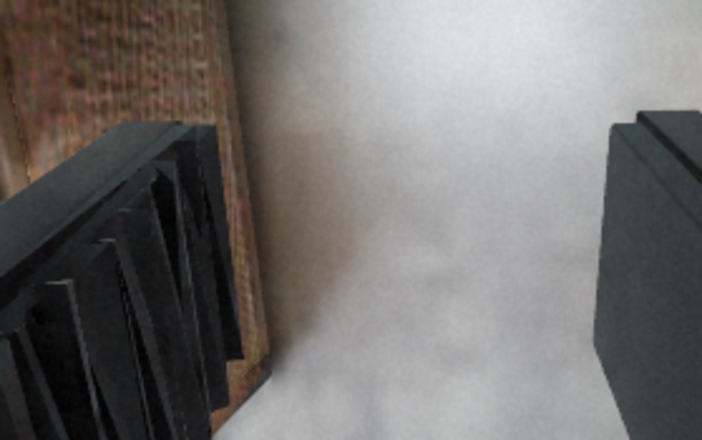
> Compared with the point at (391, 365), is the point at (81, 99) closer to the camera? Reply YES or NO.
YES
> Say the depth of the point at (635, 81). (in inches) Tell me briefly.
Around 8.9 inches.
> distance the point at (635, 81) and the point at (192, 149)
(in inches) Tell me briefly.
Roughly 7.3 inches in a straight line.
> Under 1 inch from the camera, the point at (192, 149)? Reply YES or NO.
NO
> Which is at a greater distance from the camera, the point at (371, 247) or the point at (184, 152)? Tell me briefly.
The point at (371, 247) is further away.
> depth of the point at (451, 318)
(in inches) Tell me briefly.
It's 10.5 inches away.
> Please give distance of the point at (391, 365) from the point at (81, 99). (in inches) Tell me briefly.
I'd say 5.6 inches.
